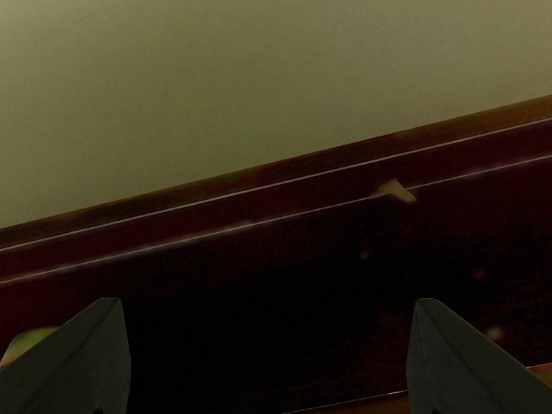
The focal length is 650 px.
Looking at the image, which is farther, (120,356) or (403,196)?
(403,196)

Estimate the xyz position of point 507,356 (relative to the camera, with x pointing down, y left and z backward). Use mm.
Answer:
(16, -24, -69)

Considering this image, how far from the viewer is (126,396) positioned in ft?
0.304

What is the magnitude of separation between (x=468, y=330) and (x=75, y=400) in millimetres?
45

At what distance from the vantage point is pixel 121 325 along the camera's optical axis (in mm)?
89

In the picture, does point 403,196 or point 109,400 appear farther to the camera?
point 403,196

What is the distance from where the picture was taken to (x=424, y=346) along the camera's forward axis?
84 millimetres

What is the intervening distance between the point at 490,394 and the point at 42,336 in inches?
20.93

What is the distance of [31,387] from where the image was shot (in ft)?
0.201

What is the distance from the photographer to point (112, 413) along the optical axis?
85mm

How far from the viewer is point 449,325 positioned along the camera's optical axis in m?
0.078

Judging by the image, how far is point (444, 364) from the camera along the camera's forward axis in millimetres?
74

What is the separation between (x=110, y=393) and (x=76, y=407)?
0.014 metres

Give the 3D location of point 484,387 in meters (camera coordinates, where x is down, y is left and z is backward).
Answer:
(0.017, -0.020, -0.062)

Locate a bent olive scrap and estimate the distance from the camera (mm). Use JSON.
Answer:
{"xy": [394, 183], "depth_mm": 470}

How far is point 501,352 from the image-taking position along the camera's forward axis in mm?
70

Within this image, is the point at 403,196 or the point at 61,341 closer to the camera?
the point at 61,341

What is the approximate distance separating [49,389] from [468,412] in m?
0.042
